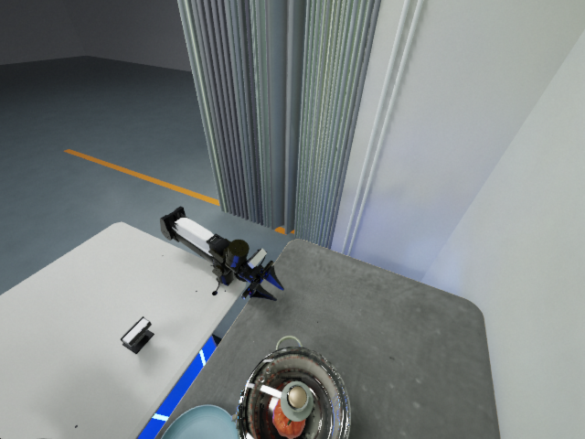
how much further is the spot at pixel 321,149 than the spot at pixel 248,344 from the cam
Tell me briefly.
It's 0.765 m farther away.
In this picture, how far from the camera is the spot at pixel 505,194? Tell me briefly.
Around 0.992 m.
Range to the spot at pixel 579,359? Tell me briefly.
I'd estimate 0.484 m.
So how far is the spot at pixel 480,143 from the spot at pixel 505,194? Tell me briefly.
They're about 0.309 m apart.
Is it the case that the spot at pixel 480,143 lies farther from the camera than the spot at pixel 429,252?
no
How far from the camera would you say the spot at pixel 425,65 is? Tell me briefly.
Around 1.076 m.
What's the 3D distance the spot at pixel 248,344 to the spot at pixel 321,149? Tell me briefly.
Looks like 1.171 m.
Let me check the distance from the spot at pixel 425,65 to the spot at pixel 429,252. Tell me briefly.
My estimate is 1.119 m.
